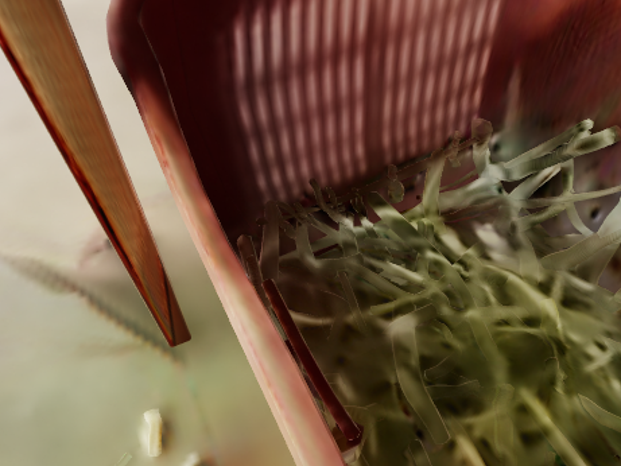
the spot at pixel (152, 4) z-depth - 37.4cm
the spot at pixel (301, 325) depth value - 55.1cm
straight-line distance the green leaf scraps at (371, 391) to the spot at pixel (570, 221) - 22.3cm
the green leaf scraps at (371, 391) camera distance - 49.7cm
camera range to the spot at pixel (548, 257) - 55.6cm
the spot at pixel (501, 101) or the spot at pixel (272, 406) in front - the spot at pixel (272, 406)
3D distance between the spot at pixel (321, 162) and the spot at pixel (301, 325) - 13.3cm
